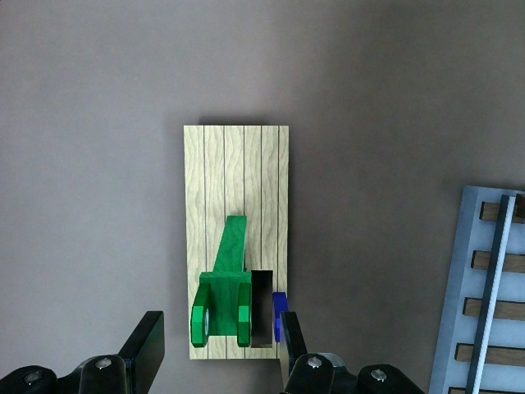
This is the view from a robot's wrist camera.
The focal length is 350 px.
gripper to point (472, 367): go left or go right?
right
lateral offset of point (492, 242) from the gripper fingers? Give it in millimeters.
right 226 mm
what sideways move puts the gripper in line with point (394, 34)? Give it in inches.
right 5.3 in
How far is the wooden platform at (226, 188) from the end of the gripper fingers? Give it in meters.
around 0.147 m
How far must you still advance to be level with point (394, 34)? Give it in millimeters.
around 160 mm
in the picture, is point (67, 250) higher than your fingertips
yes
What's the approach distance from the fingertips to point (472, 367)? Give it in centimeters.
around 14.5 cm
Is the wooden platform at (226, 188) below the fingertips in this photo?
no
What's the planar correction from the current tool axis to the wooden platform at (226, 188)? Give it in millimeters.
left 8 mm, then up 51 mm
